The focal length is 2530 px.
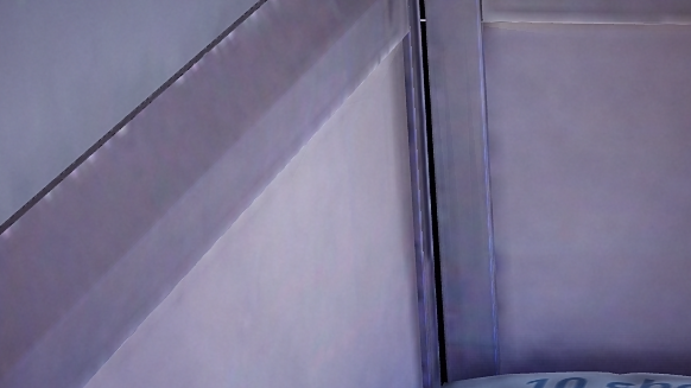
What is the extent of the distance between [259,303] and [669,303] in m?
0.157

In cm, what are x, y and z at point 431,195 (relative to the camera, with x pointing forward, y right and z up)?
(65.9, 2.2, 0.0)

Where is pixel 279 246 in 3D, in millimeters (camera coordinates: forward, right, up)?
(544, -14, -11)

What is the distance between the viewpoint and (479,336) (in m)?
0.668

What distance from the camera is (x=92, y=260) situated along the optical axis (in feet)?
1.445

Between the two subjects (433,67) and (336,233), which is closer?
(336,233)

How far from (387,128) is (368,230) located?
0.029m

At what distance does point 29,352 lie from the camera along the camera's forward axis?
412 millimetres

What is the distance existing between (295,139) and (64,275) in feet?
0.405

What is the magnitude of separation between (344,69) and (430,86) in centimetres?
7.0

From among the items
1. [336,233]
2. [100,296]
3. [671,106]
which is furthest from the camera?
[671,106]

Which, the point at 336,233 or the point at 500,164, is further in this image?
the point at 500,164

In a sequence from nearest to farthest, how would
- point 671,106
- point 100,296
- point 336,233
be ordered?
point 100,296
point 336,233
point 671,106

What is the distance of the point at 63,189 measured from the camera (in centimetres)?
44.0

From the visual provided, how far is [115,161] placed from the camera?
0.461 meters

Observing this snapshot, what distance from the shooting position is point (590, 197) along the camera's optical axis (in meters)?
0.648

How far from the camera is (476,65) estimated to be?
0.641 meters

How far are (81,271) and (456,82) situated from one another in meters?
0.225

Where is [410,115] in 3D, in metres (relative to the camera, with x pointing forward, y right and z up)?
(0.641, 0.016, 0.020)

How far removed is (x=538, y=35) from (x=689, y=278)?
74mm

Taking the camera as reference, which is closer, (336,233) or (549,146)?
(336,233)

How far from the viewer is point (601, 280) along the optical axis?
65.5 centimetres

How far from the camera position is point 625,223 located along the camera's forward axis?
2.125 ft
